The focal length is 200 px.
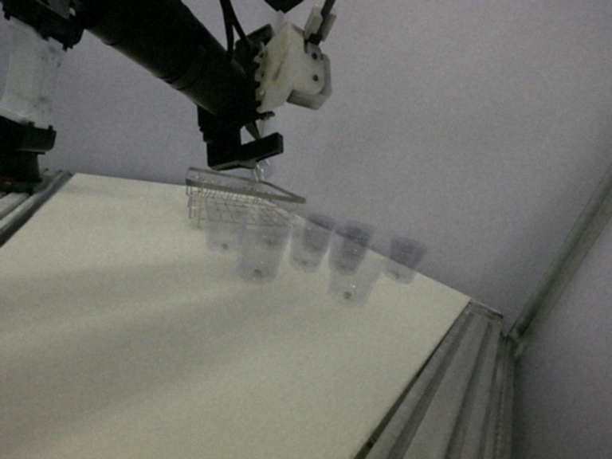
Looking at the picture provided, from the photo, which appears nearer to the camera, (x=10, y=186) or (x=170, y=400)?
(x=170, y=400)

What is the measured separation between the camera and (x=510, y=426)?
0.232 meters

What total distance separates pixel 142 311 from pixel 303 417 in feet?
0.639

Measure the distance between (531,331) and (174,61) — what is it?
26.78 inches

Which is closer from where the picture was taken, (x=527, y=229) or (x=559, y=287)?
(x=559, y=287)

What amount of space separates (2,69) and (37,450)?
42.46 inches

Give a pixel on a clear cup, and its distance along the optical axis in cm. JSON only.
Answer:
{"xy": [305, 240], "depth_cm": 36.4}

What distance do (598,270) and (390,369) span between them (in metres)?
0.339

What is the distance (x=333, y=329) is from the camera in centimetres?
25.8

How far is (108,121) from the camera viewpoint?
0.770 metres

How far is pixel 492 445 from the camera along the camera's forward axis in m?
0.213

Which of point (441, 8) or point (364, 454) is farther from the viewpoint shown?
point (364, 454)

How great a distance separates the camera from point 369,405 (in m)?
0.177

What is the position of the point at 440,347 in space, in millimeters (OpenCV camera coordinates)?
(194, 170, 290)

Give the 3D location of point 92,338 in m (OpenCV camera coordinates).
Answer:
(-0.189, 0.097, 0.179)

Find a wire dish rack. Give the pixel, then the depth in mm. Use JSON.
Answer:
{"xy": [227, 189], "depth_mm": 466}

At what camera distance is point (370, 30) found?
676mm

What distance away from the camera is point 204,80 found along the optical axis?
17.2cm

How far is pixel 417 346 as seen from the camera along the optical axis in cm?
26.3
